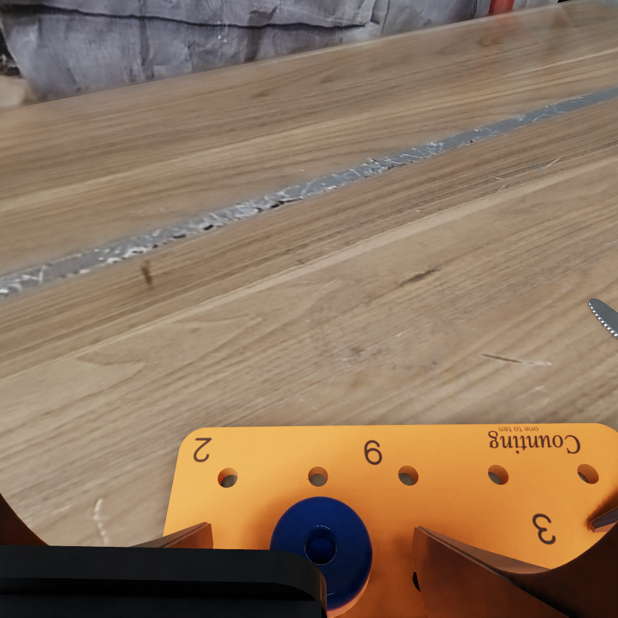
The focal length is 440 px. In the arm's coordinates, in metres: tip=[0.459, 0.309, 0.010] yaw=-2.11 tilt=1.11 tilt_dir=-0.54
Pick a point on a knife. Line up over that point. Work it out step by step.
Knife: pixel (607, 321)
Going straight down, the gripper lands at: (312, 540)
Error right in the image ~ 0.175 m
Error up in the image ~ 0.129 m
Image right, in the arm's axes = (cos(yaw), sin(yaw)) = (cos(-2.11), sin(-2.11)) = (-0.513, -0.858)
Image up, in the arm's axes = (-sin(yaw), cos(yaw)) = (0.858, -0.513)
Move = error right * image right + error up * image up = 0.175 * (-0.513, -0.858) + 0.129 * (0.858, -0.513) = (0.021, -0.216) m
Target = tip + move = (0.459, 0.309) + (0.021, -0.216) = (0.480, 0.093) m
Length of the move = sqrt(0.021**2 + (-0.216)**2) = 0.217 m
Lined up to begin with (within 0.02 m)? 0.217 >= 0.02, so no
